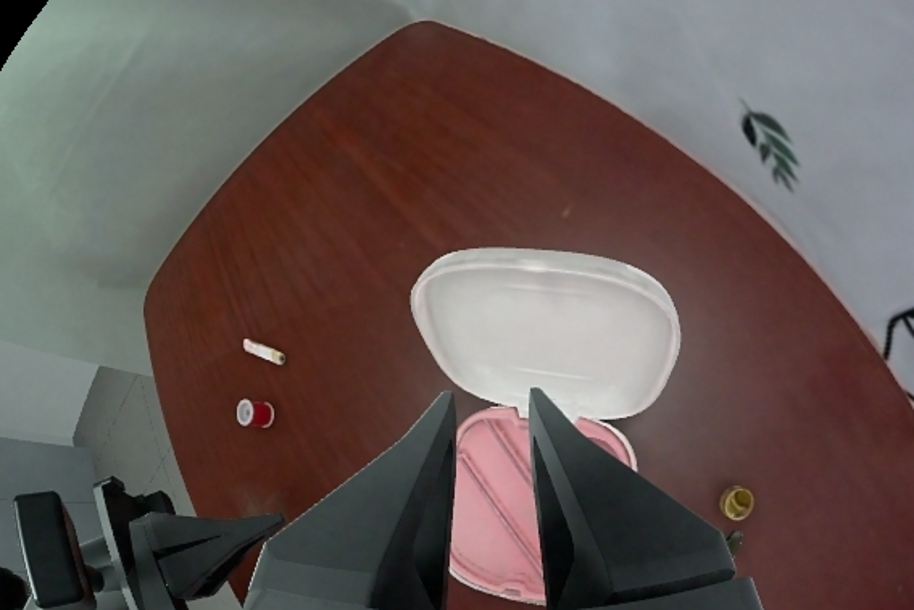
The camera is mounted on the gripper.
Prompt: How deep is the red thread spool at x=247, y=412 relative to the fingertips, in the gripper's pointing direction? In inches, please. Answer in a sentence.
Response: The forward distance from the fingertips along the approach axis to the red thread spool at x=247, y=412 is 4.9in.

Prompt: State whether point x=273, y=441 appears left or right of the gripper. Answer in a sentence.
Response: For alignment with point x=273, y=441, the direction of travel is left.

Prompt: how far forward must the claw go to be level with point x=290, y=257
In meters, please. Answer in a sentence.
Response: Projected onto the approach axis, the distance from the fingertips to point x=290, y=257 comes to 0.251m.

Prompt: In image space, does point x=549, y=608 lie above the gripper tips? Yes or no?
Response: No.

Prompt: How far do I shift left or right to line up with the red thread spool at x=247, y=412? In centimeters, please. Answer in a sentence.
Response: Lining my fingers up with the red thread spool at x=247, y=412 takes a sideways move of 21.2cm to the left.

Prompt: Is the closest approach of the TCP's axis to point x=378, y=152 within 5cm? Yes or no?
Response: No

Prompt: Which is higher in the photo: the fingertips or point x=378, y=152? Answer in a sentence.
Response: Point x=378, y=152 is higher in the photo.

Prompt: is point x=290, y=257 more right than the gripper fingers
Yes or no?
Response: No

